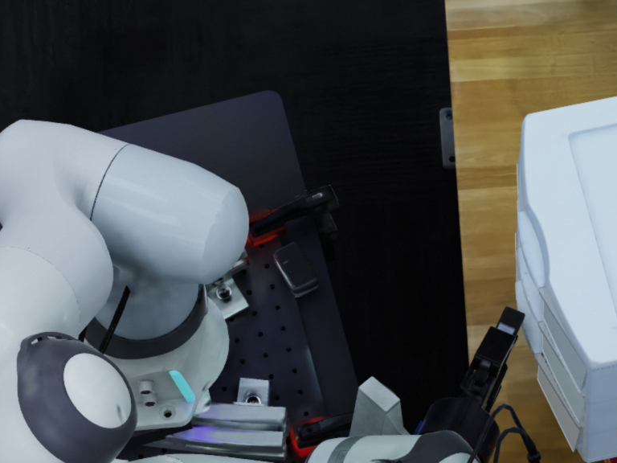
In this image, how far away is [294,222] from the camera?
2.827 metres

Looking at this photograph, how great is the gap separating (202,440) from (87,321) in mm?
440

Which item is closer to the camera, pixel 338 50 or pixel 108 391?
pixel 108 391

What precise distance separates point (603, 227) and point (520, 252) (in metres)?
0.120

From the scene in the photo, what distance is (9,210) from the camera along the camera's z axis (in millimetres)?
2319

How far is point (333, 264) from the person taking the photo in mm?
3600

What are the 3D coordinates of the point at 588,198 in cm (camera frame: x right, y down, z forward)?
(26.7, -3.1, 248.0)

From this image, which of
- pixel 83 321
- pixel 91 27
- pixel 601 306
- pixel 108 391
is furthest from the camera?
pixel 91 27

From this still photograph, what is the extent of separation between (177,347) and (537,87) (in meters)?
0.565

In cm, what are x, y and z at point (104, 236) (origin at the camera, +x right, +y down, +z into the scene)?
(-18.4, 0.5, 234.7)

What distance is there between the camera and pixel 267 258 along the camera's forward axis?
2.799m

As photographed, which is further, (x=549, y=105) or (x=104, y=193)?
(x=549, y=105)

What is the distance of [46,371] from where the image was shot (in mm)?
2074

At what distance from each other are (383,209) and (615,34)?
0.788 m

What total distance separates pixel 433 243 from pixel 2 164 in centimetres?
132.1

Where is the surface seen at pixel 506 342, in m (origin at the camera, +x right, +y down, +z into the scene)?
(0.193, 0.108, 2.535)

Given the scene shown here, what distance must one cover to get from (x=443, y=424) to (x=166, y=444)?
1.111ft

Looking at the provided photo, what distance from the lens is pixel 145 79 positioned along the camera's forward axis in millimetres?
3752

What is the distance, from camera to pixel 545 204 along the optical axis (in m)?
2.476

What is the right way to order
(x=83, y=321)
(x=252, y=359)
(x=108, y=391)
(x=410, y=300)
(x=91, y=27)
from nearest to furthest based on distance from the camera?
1. (x=108, y=391)
2. (x=83, y=321)
3. (x=252, y=359)
4. (x=410, y=300)
5. (x=91, y=27)

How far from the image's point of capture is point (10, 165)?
235.7cm

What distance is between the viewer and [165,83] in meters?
3.746
